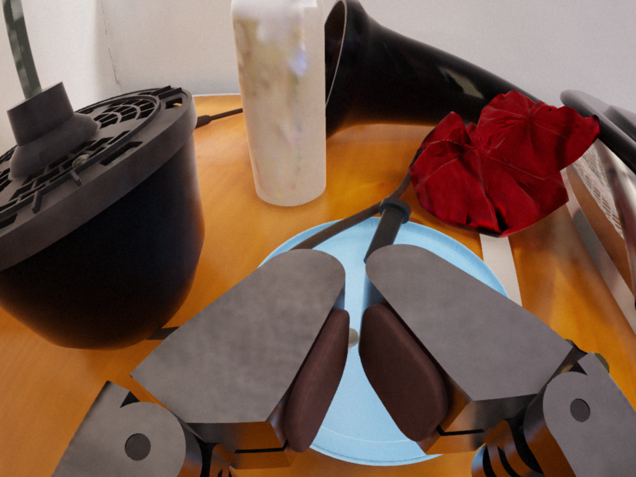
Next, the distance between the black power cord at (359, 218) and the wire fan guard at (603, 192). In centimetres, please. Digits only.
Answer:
15.9
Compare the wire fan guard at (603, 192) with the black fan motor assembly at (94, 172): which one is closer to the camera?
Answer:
black fan motor assembly
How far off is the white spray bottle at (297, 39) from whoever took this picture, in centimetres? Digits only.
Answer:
12.5
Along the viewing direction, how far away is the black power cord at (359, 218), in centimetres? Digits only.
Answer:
16.3
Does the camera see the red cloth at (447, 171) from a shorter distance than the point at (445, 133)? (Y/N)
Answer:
Y
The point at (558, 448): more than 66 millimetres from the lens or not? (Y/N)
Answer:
N
